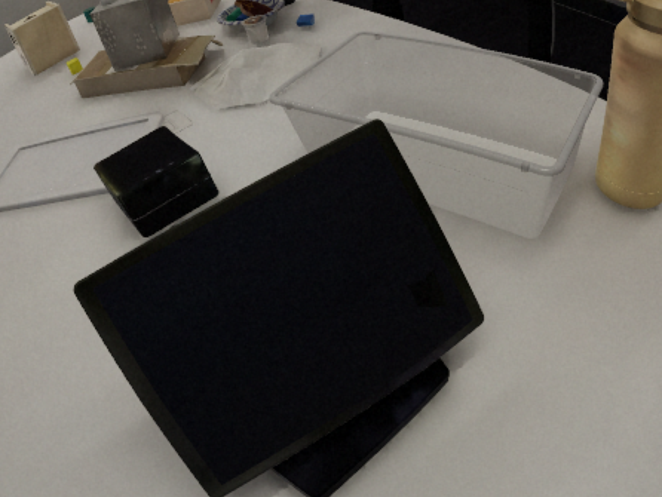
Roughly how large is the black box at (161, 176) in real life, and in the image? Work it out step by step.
True size ≈ 11.6 cm
Edges: (117, 203), (199, 154)
Size in pixels = √((199 − 117)² + (203 − 154)²) = 96 px
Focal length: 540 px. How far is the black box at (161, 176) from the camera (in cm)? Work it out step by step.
Depth = focal length × true size / size in pixels = 540 × 11.6 / 96 = 65.2 cm
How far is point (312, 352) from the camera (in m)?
0.38
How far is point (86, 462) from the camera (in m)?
0.46
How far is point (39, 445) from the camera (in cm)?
48.7
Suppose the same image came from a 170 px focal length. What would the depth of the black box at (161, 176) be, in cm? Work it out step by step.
Depth = focal length × true size / size in pixels = 170 × 11.6 / 96 = 20.5 cm
